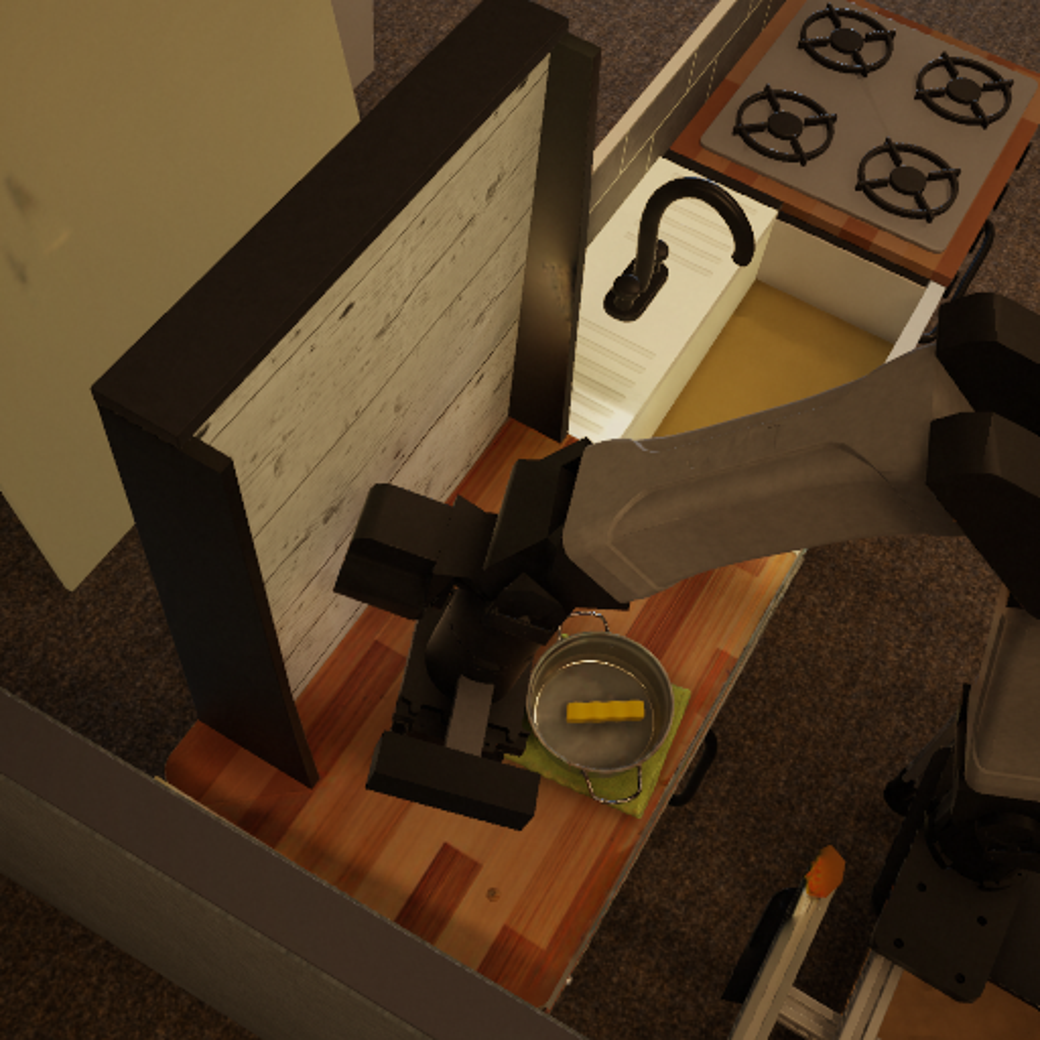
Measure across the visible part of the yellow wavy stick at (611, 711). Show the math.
Actual span ~ 5.1 cm
Edge pixels: (567, 711), (643, 711)
Apparent span = 643 - 567 = 76 px
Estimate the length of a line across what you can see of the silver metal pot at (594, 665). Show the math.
Actual span ~ 9.7 cm
Edge pixels: (537, 662), (656, 751)
Apparent span = sqrt((656 - 537)**2 + (751 - 662)**2) = 149 px
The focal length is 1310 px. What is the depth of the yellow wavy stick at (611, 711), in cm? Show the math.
Distance = focal length * actual span / apparent span = 1310 * 5.1 / 76 = 87.9 cm
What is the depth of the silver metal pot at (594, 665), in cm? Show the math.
Distance = focal length * actual span / apparent span = 1310 * 9.7 / 149 = 85.3 cm
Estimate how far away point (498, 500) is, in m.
0.97
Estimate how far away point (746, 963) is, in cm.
82.7
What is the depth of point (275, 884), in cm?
56.8
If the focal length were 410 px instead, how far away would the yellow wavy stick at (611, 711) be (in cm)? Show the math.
Distance = focal length * actual span / apparent span = 410 * 5.1 / 76 = 27.5 cm
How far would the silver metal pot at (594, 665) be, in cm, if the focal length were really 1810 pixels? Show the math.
Distance = focal length * actual span / apparent span = 1810 * 9.7 / 149 = 117.8 cm
